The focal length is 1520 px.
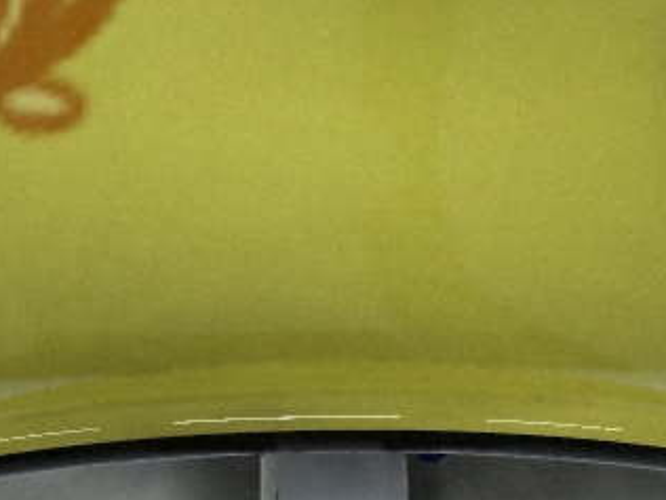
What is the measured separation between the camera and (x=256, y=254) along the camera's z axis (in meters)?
0.091

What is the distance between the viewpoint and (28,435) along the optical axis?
8.3 centimetres

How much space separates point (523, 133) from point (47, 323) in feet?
0.105

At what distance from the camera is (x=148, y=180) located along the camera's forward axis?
9.4cm

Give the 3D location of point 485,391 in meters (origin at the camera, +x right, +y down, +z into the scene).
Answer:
(0.008, 0.008, 0.083)

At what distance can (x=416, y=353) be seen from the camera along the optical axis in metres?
0.087

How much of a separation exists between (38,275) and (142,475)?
7.5cm

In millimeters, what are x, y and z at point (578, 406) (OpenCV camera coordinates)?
(13, 9, 83)

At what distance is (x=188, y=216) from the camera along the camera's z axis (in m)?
0.093

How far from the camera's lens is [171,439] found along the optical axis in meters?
0.081

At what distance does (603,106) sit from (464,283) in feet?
0.058

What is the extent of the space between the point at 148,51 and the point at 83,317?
19mm

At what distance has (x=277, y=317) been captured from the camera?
8.8cm

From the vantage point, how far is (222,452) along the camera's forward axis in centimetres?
8.2

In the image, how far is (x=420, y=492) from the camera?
169mm

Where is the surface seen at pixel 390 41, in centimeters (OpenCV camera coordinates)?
(0.4, -1.3, 9.8)
